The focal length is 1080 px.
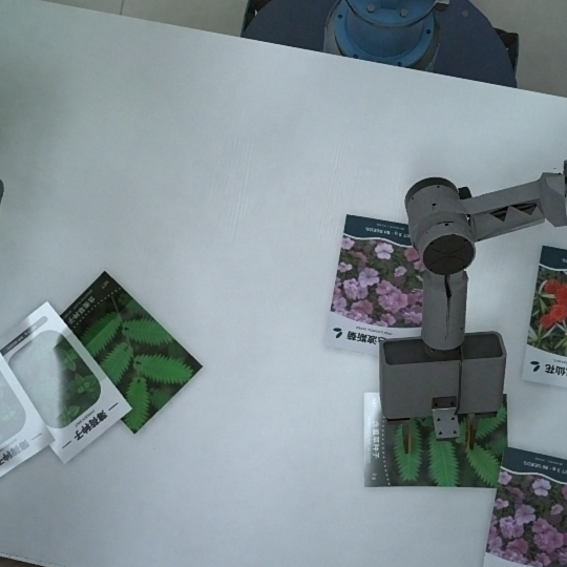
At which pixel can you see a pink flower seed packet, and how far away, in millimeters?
(538,517), 1299 millimeters

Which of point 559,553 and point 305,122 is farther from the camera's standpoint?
point 305,122

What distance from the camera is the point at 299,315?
1351mm

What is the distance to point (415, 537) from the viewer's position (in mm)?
1304

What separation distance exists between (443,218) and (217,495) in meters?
0.454

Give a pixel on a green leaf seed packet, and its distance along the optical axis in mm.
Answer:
[142,341], 1344 mm

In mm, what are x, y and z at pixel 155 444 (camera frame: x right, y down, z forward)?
(-156, 197, 1327)

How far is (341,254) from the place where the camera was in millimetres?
1358

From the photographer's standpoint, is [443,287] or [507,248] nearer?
[443,287]

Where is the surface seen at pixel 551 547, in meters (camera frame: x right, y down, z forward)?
(0.319, 0.314, 1.294)

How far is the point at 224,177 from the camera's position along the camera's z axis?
138.2 cm

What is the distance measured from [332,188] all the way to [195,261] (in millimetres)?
197

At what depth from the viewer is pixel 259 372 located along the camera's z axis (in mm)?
1340

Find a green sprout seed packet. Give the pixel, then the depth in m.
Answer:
(8,421), 1.328 m

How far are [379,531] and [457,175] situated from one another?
45.4 centimetres

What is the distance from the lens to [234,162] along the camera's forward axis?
54.53 inches

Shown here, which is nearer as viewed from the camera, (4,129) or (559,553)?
(559,553)

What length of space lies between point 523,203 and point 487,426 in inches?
12.85

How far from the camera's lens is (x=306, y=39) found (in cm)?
189.9

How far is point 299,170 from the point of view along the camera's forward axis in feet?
4.533
